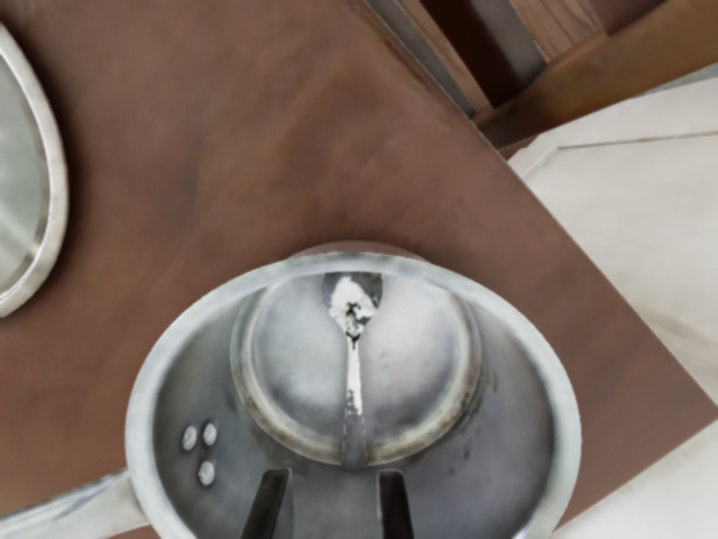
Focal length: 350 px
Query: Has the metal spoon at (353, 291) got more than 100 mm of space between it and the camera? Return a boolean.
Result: True
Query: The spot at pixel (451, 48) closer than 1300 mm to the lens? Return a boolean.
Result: True
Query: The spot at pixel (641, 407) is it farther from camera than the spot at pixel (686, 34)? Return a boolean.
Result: True
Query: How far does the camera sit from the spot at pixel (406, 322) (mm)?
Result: That's 188 mm.
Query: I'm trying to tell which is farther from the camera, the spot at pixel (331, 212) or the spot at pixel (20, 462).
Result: The spot at pixel (20, 462) is deeper.
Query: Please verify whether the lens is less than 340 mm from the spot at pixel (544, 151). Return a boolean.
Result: False
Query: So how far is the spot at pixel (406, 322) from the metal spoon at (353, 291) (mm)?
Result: Best guess: 34 mm.
